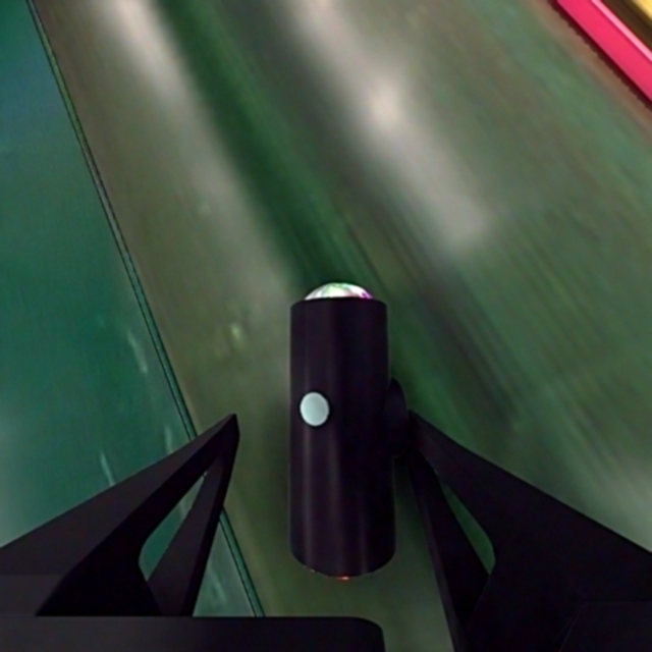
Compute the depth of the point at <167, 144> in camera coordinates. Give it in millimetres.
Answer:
179 millimetres
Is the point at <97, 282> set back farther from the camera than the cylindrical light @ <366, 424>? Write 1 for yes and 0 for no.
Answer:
1
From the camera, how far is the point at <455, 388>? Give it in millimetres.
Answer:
132 millimetres
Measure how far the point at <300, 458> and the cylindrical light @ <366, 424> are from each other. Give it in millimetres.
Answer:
28 millimetres
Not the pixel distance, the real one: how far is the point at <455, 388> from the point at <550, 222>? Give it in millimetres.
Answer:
95 millimetres
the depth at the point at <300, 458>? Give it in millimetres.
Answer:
101 millimetres
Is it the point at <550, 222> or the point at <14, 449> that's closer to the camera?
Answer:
The point at <550, 222>
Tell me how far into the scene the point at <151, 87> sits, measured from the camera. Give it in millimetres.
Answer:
188 millimetres
